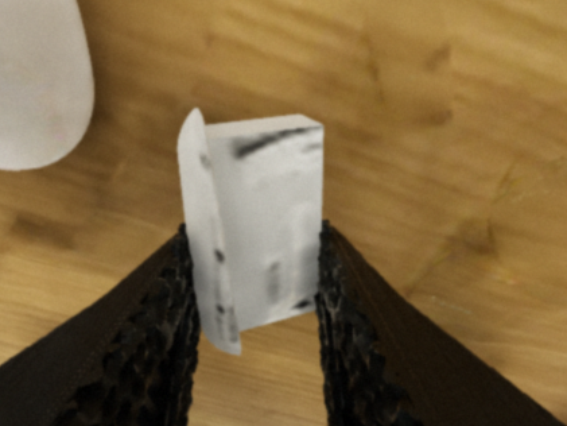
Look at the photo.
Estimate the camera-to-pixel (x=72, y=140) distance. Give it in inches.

Around 4 in.

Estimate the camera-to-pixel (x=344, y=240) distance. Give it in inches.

Around 3 in.

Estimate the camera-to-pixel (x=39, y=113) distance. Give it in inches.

Around 3 in.

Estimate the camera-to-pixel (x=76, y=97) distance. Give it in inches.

Around 3 in.

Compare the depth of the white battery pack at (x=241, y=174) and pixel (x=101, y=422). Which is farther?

The white battery pack at (x=241, y=174).

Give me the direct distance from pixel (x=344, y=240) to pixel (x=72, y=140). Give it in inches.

Around 3 in.

